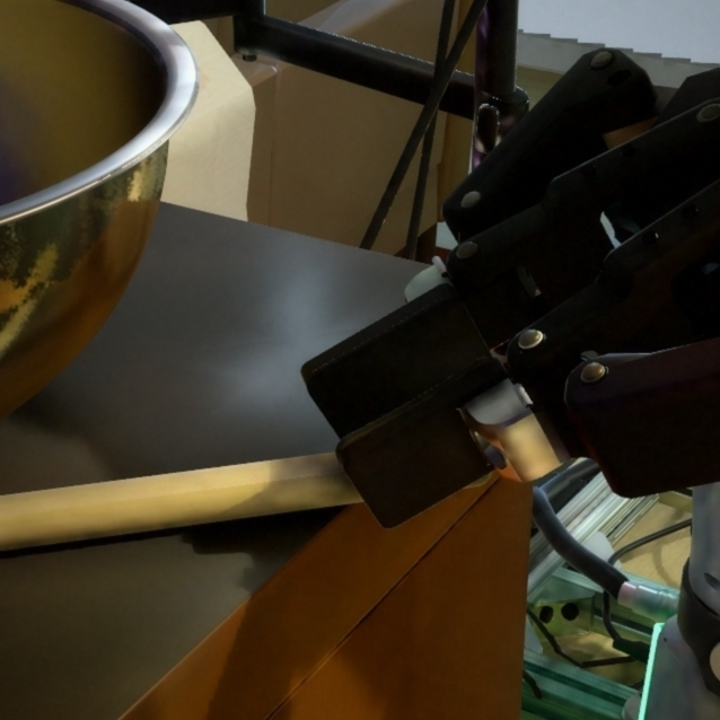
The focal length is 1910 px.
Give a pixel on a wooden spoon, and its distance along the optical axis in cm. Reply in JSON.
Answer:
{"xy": [81, 517], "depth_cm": 38.3}

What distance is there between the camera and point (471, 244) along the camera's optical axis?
0.402 metres

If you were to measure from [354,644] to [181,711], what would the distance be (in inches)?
2.80

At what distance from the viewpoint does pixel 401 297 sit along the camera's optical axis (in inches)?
19.36

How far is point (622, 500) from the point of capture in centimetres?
152.9

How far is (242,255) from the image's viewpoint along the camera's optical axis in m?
0.514

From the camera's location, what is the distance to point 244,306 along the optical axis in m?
0.486

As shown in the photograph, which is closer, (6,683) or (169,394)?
(6,683)

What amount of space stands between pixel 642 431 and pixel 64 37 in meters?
0.195

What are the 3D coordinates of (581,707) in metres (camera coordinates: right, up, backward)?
(0.151, -0.236, -1.299)

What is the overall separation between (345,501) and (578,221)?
0.248 feet

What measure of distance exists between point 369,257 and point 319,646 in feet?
0.457

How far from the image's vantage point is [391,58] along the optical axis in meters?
1.496

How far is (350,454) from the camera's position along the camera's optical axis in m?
0.377

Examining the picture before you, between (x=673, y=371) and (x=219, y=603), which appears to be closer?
(x=673, y=371)

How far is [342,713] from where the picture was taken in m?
0.424

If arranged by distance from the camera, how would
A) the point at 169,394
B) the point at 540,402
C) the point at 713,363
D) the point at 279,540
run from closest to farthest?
the point at 713,363, the point at 540,402, the point at 279,540, the point at 169,394

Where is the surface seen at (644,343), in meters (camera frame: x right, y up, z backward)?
(0.056, 0.003, -0.374)
